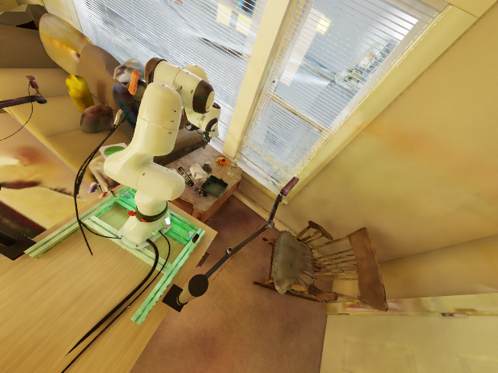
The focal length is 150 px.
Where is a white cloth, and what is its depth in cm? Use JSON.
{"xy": [203, 176], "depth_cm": 131.8}
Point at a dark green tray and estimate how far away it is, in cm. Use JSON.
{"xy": [219, 186], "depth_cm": 136.6}
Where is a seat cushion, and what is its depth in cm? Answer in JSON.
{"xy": [286, 255], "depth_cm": 132.9}
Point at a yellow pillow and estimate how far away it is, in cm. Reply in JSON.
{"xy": [81, 93], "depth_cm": 134.0}
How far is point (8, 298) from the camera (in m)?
0.509
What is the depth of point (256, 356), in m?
1.217
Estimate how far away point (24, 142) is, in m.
1.545
